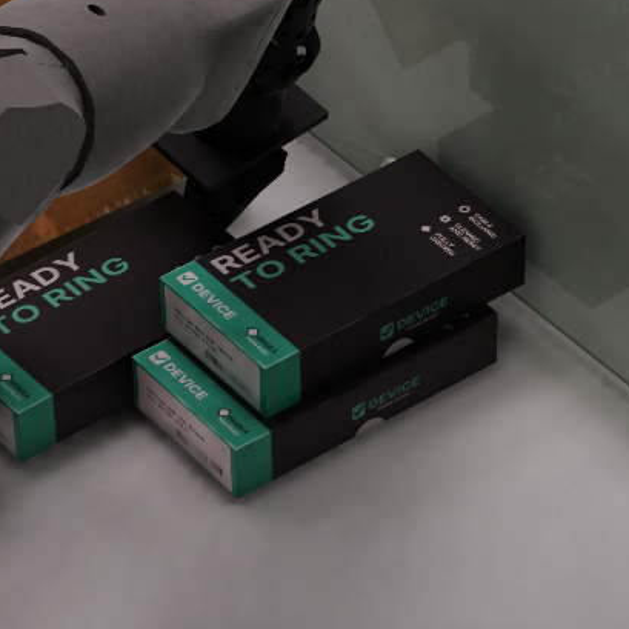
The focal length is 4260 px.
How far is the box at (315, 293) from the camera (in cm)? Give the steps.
True span ≈ 20.4 cm
Endpoints: (196, 356), (487, 204)
Span in pixels = sqrt((487 - 196)^2 + (356 - 204)^2) = 328 px
Depth = focal length * true span / span in pixels = 4260 * 20.4 / 328 = 265.0 cm
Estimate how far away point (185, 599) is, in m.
2.445
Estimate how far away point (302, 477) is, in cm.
252.2
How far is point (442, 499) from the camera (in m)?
2.508
